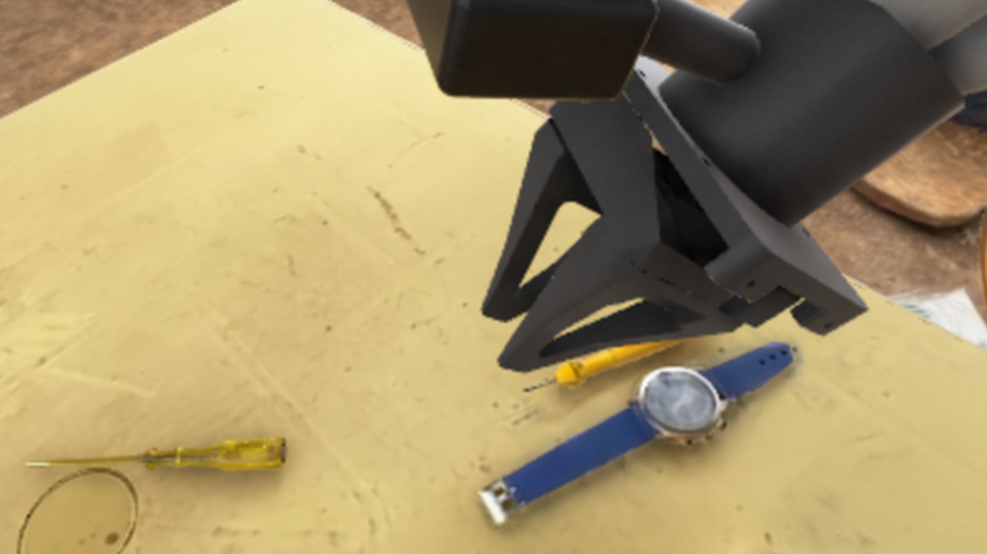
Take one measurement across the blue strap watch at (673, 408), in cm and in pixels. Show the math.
Real span ≈ 14.4 cm
Edges: (490, 483), (792, 360)
Span in the image = √((792 - 490)² + (483 - 360)²) = 326 px
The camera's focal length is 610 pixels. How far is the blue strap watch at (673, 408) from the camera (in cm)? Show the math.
Depth = focal length · real span / span in the image = 610 · 14.4 / 326 = 26.9 cm
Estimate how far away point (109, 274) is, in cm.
34.8
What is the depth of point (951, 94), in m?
0.139
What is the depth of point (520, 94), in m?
0.125
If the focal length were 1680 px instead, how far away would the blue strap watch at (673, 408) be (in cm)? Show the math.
Depth = focal length · real span / span in the image = 1680 · 14.4 / 326 = 74.2 cm
